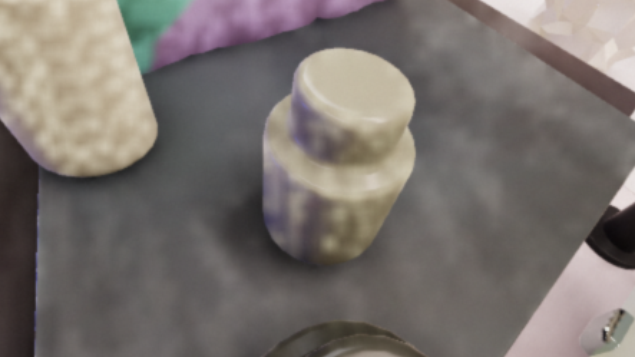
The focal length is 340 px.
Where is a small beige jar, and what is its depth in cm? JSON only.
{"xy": [359, 162], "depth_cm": 5.7}
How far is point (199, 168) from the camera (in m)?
0.089
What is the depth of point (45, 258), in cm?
6.9
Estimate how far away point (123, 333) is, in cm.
6.4
